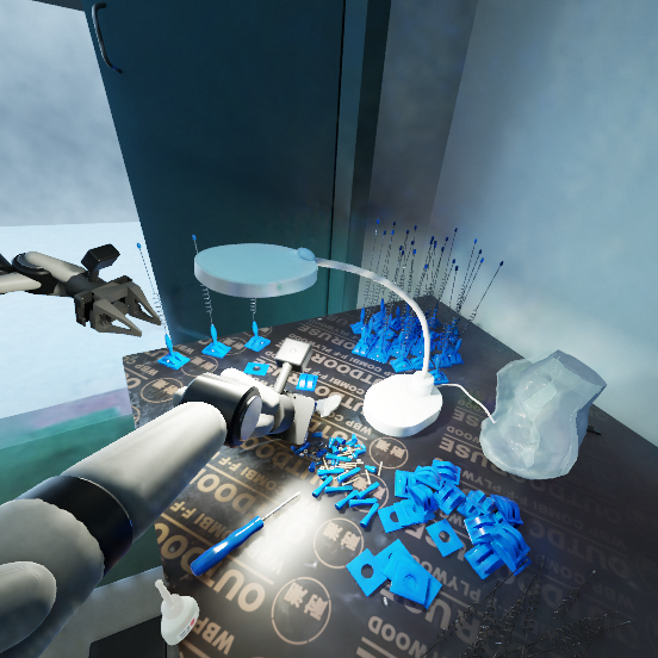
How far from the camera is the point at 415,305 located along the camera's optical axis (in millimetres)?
551

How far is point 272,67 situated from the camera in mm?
847

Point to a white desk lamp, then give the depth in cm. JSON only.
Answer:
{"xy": [271, 274], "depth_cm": 38.6}

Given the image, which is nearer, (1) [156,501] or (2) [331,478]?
(1) [156,501]

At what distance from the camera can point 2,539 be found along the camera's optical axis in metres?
0.170

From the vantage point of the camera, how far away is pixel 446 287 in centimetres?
101.9

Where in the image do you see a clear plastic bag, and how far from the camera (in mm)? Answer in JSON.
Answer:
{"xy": [528, 439], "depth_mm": 535}

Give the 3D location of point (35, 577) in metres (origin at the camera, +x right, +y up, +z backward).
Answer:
(-0.119, -0.105, -0.154)

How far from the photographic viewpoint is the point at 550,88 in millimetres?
679

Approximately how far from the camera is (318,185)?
0.913 m

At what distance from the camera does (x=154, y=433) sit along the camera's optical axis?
0.873 feet

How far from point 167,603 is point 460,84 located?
3.620 feet

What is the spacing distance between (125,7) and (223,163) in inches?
13.88

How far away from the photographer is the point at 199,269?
0.375 meters

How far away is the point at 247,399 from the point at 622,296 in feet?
2.310

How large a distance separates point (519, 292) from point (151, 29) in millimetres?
1046

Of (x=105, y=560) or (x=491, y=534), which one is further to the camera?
(x=491, y=534)

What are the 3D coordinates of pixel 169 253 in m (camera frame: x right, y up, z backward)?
(-0.496, 0.229, -1.267)

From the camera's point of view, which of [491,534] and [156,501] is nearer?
[156,501]
